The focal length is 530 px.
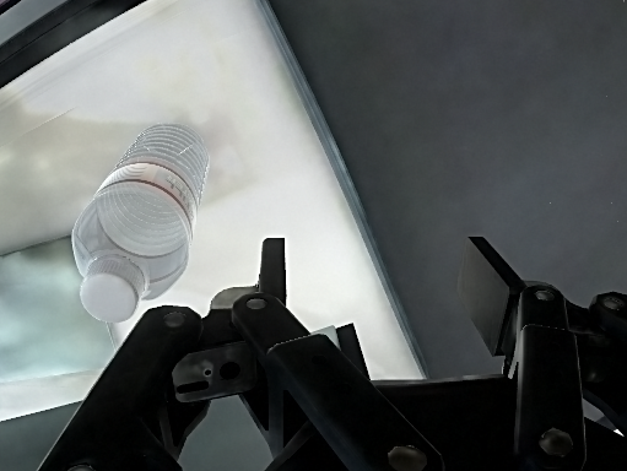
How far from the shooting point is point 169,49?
351 millimetres

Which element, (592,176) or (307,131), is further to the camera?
(592,176)

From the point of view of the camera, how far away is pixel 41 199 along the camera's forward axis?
0.39m

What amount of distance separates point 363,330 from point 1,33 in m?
0.46

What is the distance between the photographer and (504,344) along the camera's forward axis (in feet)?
0.45

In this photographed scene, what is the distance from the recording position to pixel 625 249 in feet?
1.53

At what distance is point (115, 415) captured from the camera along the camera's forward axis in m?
0.08

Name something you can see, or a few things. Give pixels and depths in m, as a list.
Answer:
- water bottle (138, 209): 0.235 m

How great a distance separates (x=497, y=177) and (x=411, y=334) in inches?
5.97

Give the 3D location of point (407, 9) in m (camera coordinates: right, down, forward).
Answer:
(0.068, -0.161, 0.352)

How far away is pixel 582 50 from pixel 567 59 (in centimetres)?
1.6

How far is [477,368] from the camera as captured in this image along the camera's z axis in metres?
0.51

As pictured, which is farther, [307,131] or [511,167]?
[511,167]

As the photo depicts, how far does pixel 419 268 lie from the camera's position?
448 millimetres

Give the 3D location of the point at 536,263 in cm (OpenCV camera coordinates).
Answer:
(20.6, 2.5, 46.0)

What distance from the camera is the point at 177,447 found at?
10.6cm
